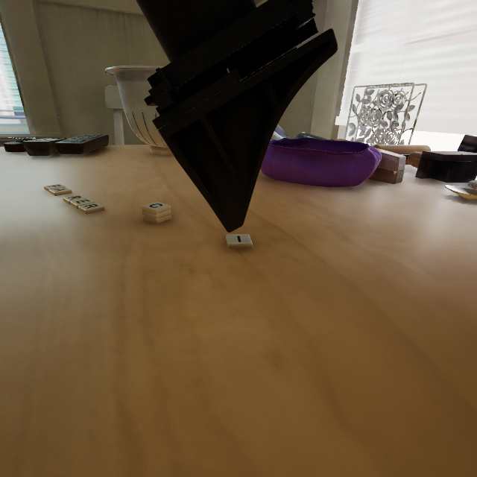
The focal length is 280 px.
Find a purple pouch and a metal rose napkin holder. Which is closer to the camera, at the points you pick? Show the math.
Purple pouch: pixel (333, 167), depth ≈ 38.6 cm
Metal rose napkin holder: pixel (351, 133), depth ≈ 70.3 cm
Depths: 38.6 < 70.3
Answer: purple pouch
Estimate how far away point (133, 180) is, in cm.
39.3
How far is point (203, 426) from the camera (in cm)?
9.2
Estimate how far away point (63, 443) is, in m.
0.086
